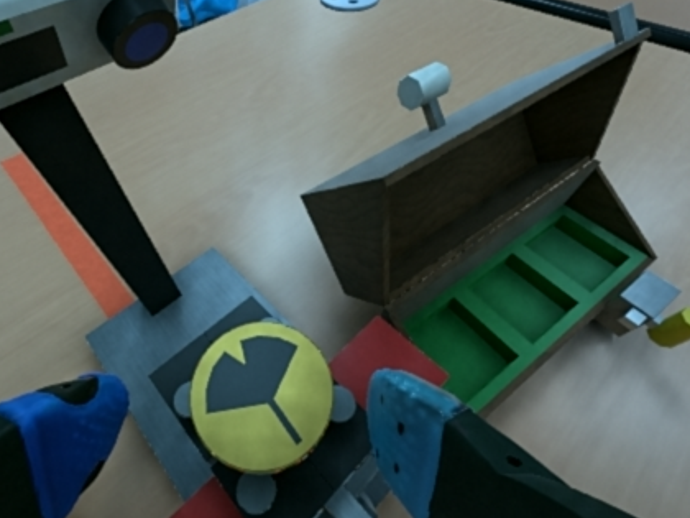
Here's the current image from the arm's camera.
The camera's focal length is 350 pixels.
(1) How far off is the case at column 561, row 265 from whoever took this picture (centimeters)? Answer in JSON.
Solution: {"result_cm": 26.4}
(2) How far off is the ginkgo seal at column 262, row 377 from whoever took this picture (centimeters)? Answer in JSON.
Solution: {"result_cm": 9.8}
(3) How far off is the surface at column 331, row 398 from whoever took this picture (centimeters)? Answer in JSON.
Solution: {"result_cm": 9.8}
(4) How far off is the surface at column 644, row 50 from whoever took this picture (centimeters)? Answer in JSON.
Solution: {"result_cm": 46.2}
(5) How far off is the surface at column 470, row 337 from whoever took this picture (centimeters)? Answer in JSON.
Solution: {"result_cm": 22.6}
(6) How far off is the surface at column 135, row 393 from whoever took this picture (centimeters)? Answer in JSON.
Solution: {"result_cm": 17.4}
